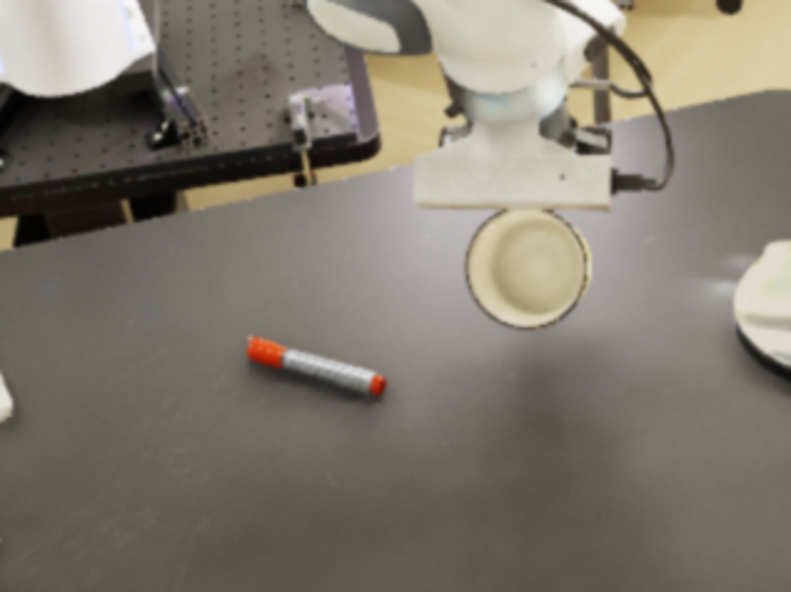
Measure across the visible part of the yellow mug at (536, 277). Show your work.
Real size: about 9.4 cm
Edges: (484, 224), (570, 311)
Size in pixels = sqrt((570 - 484)^2 + (311 - 224)^2) = 122 px
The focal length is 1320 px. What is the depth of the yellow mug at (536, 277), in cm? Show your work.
Depth = focal length * real size / size in pixels = 1320 * 9.4 / 122 = 101.7 cm
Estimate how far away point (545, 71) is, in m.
0.867
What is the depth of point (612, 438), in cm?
101.8
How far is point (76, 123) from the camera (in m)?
1.486
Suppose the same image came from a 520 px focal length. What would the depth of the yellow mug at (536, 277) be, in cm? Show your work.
Depth = focal length * real size / size in pixels = 520 * 9.4 / 122 = 40.1 cm
